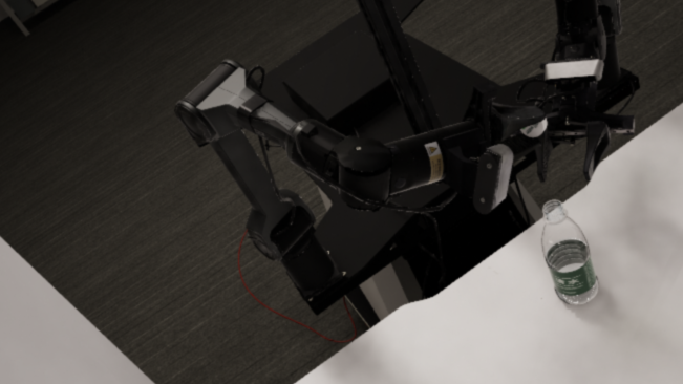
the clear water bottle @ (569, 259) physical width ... 59 mm.
